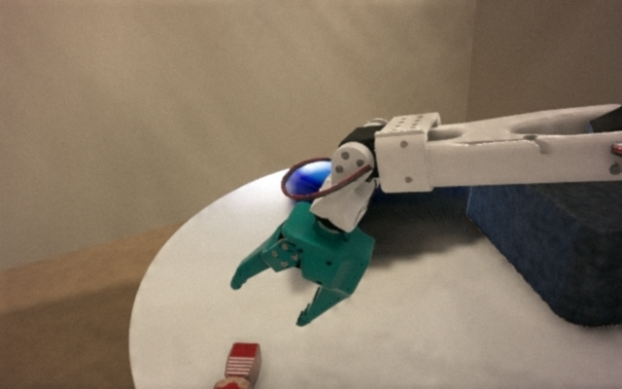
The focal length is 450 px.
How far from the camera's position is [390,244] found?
1.819 ft

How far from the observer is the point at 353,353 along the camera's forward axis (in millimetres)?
393

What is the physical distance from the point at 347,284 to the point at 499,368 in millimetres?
160

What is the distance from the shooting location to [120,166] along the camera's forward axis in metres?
2.022

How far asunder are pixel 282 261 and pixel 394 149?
0.117 m

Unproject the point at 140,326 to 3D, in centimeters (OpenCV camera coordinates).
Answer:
(-16.8, 13.0, 44.2)

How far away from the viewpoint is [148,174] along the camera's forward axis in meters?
2.092

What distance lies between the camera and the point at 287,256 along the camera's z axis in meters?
0.310

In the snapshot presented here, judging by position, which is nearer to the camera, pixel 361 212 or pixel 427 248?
pixel 361 212

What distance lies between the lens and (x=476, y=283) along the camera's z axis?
474mm

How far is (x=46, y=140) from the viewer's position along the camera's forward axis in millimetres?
1844

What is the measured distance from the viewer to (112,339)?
1499 millimetres

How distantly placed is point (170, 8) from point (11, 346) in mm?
1413

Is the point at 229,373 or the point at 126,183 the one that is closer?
the point at 229,373

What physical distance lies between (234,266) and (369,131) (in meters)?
0.307

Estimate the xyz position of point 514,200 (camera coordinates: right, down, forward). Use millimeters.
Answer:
(221, 7, 487)

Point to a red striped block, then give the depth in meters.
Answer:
(241, 367), 0.361 meters

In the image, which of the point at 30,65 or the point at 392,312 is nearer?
the point at 392,312
